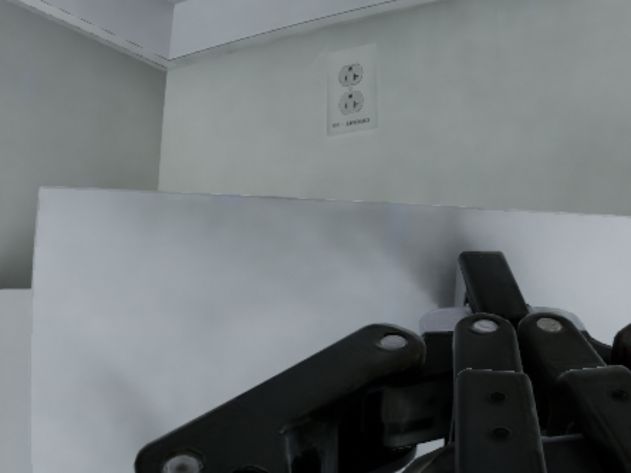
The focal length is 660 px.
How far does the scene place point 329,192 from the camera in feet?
2.77

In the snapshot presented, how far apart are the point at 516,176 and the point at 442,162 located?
0.09 m

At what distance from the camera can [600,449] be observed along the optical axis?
0.284 ft

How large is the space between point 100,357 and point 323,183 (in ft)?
2.31

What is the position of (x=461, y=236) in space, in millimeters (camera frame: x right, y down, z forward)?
(39, 0, 177)

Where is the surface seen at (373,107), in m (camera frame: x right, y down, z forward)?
(0.072, -0.163, 0.823)

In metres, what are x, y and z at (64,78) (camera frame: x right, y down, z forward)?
(-0.346, -0.214, 0.851)

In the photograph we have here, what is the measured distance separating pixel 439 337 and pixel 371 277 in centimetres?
4.2

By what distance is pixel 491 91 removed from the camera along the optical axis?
747 mm

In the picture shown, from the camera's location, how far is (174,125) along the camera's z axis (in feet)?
3.30

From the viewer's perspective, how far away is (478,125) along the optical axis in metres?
0.75

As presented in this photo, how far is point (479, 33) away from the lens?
76.3 cm

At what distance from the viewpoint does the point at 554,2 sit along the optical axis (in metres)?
0.72

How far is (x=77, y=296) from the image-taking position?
0.16 metres

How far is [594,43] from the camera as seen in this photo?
68.7cm
